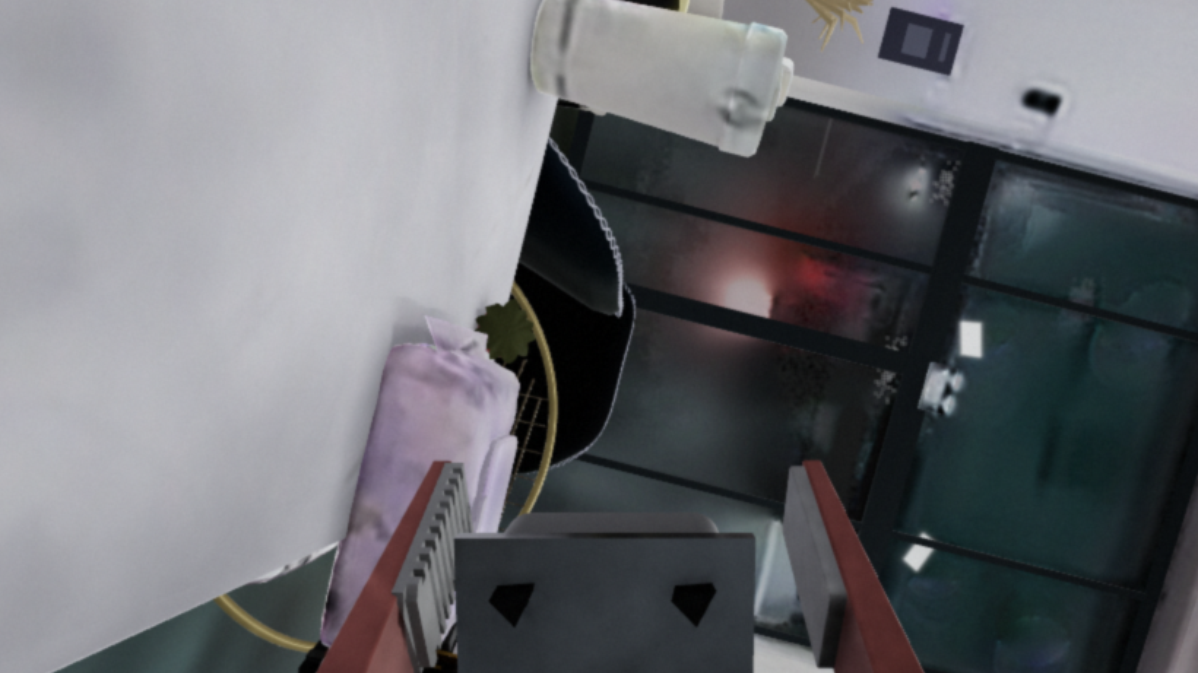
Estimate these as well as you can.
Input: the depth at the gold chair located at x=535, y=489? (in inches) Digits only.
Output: 46
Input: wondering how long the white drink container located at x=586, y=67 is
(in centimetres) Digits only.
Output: 13
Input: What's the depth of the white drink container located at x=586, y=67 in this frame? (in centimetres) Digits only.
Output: 49
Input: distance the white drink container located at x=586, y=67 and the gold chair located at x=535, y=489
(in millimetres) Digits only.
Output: 751
